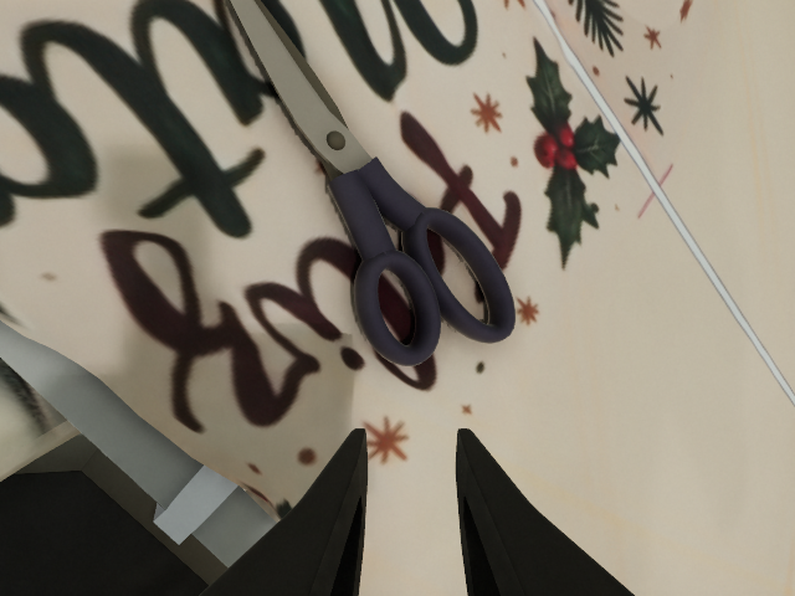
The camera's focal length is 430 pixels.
Q: how far should the hand go to the side and up or down to be in front of the purple handled scissors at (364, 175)
A: 1.9 cm left and 4.8 cm up in the end effector's frame.
Q: What is the depth gap between the gripper fingertips and the purple handled scissors, along the approach direction only?
A: The purple handled scissors are 10.1 cm ahead.
Q: Is pixel (617, 424) to the gripper's left or to its right?
A: Right.
Q: Which of these is nearer to the robot's fingertips: pixel (471, 119) or pixel (450, 358)?
A: Should be pixel (450, 358).
Q: how far ahead of the gripper tips is pixel (617, 424) along its axis
A: Around 11.8 cm to go.
